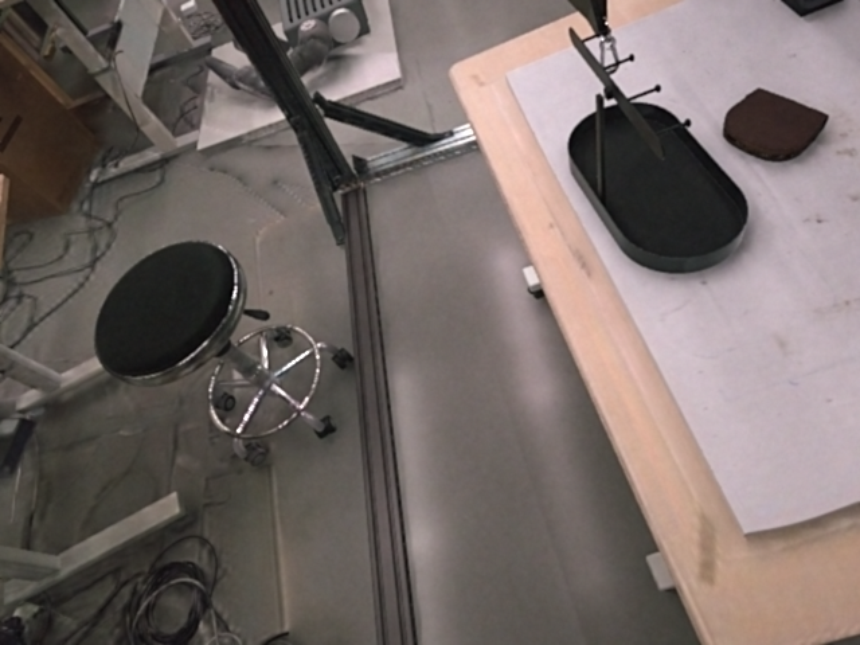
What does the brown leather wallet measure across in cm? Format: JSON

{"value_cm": 11.0}

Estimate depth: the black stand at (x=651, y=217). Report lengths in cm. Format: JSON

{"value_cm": 73.0}

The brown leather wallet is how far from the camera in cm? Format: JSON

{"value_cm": 71.8}

